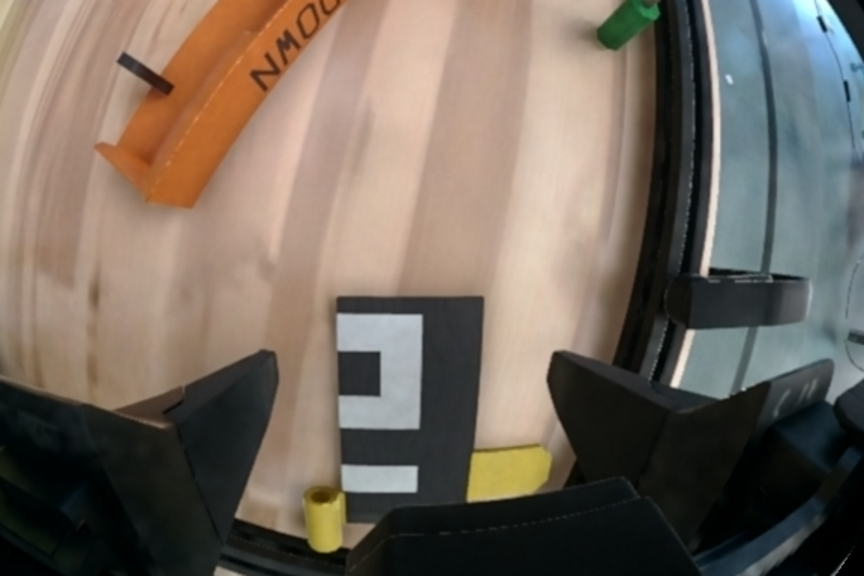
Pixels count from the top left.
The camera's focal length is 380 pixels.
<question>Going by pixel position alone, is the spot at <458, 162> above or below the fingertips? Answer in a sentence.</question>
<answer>The spot at <458, 162> appears above the fingertips in the image.</answer>
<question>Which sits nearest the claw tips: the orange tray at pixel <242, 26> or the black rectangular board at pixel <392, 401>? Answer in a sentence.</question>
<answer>The hand is nearer to either the orange tray at pixel <242, 26> or the black rectangular board at pixel <392, 401>, and that one is the black rectangular board.</answer>
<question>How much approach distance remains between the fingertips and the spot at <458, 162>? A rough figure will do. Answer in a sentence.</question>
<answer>The along-axis distance from the fingertips to the spot at <458, 162> works out to 0.04 meters.</answer>
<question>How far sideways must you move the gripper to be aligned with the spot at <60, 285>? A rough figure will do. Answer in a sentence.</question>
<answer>The left-right offset of the spot at <60, 285> with respect to the end effector is 0.17 meters left.</answer>
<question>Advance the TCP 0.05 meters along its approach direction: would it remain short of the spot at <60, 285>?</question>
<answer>no</answer>
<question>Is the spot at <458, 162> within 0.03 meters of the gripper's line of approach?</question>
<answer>no</answer>
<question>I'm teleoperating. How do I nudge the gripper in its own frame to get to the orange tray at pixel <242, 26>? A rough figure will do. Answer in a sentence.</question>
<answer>The TCP reaches the orange tray at pixel <242, 26> after a tool-frame translation of 0.07 meters left, 0.12 meters up and 0.05 meters forward.</answer>
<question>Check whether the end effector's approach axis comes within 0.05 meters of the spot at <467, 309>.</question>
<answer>yes</answer>
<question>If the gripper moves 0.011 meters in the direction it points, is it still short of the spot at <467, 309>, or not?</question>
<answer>yes</answer>
